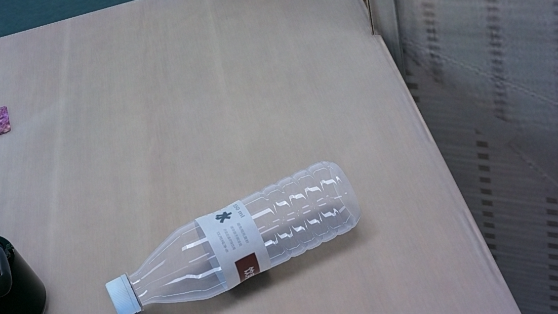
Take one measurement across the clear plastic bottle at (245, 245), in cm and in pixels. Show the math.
Actual span ≈ 5.6 cm
Edge pixels: (226, 206), (258, 272)
Apparent span = √((258 - 226)² + (272 - 206)²) = 73 px
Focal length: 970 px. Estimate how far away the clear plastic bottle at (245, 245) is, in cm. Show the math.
Depth = focal length × actual span / apparent span = 970 × 5.6 / 73 = 74.4 cm
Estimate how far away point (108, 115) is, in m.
1.015
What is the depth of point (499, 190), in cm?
107.2
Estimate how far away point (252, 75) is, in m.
1.010
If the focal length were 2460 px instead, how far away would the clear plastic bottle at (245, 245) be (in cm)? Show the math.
Depth = focal length × actual span / apparent span = 2460 × 5.6 / 73 = 188.7 cm
